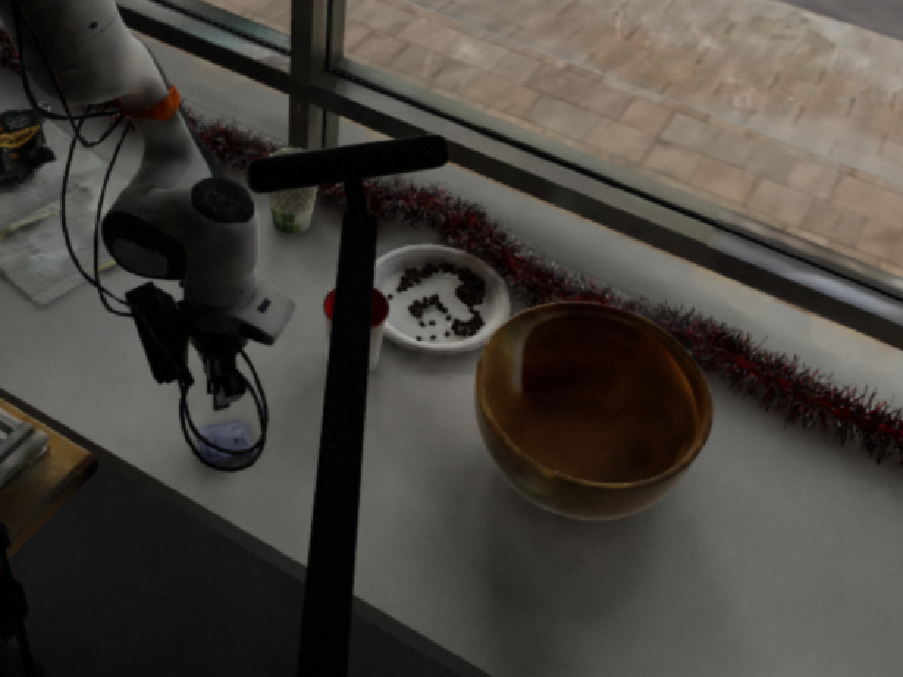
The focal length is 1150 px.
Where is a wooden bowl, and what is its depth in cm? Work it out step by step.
Position in the image: (613, 445)
Endpoints: (487, 342), (685, 474)
Size in the image = √((685 - 487)² + (474 - 342)²) = 238 px
Real size ≈ 29.3 cm
Distance from the camera = focal length × real size / size in the image = 1150 × 29.3 / 238 = 141.6 cm
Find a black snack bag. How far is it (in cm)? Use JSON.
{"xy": [3, 151], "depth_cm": 184.0}
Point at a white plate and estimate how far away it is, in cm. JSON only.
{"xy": [432, 266], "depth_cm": 176.3}
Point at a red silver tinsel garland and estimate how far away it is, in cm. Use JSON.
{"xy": [432, 204], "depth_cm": 180.3}
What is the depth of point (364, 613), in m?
1.368
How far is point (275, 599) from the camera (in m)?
2.336
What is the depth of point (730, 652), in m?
1.329
